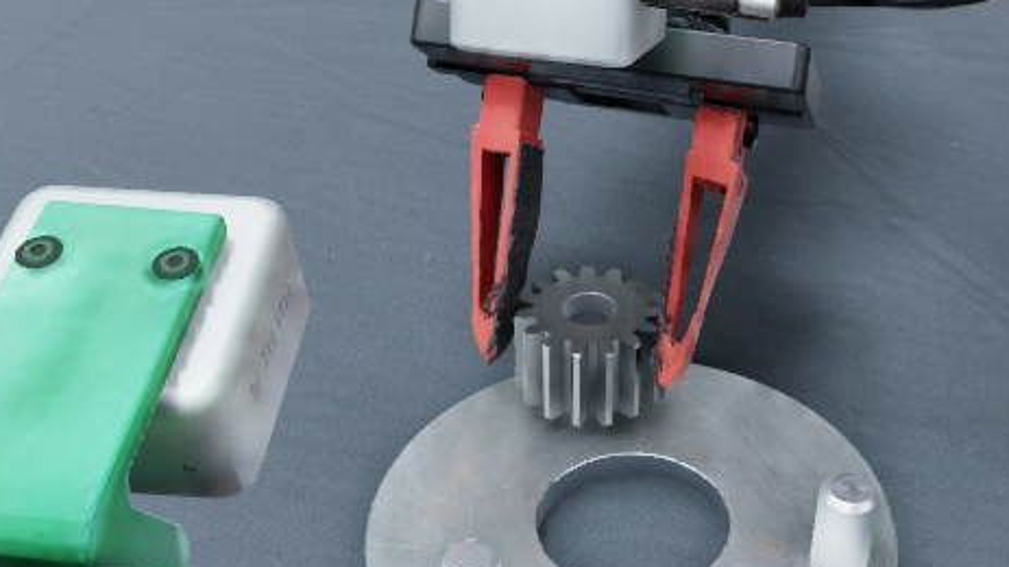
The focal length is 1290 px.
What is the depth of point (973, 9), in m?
0.640
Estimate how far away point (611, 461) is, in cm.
35.8
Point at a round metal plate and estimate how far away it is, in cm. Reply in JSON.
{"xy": [476, 480], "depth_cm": 34.7}
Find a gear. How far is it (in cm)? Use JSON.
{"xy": [552, 363], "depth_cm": 34.9}
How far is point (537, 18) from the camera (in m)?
0.276
